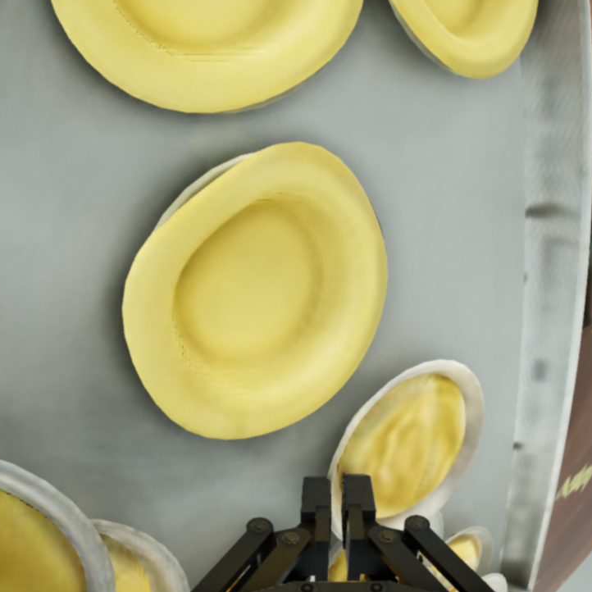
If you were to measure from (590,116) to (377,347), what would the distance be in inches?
4.75

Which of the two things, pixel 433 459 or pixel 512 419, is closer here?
pixel 433 459

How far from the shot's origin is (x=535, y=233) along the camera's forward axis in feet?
0.706

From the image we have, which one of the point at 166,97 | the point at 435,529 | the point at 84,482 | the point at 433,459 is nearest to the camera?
the point at 166,97

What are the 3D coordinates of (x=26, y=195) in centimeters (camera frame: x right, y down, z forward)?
(-5.9, -2.3, 10.9)

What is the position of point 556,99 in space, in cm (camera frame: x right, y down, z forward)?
(9.8, -7.8, 18.4)

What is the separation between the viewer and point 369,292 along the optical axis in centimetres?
15.1

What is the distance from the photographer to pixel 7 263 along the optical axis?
11.0cm

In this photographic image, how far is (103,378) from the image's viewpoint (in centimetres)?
13.1

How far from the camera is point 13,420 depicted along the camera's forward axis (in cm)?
11.9

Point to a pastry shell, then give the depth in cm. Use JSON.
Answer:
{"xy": [264, 272], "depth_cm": 14.7}

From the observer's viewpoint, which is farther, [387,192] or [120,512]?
[387,192]

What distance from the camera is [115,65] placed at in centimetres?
9.6

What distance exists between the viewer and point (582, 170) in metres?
0.189

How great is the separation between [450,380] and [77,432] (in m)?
0.124

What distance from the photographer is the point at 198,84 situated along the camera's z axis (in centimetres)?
10.7

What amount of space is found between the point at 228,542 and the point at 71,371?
0.281ft

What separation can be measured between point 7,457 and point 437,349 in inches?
6.08
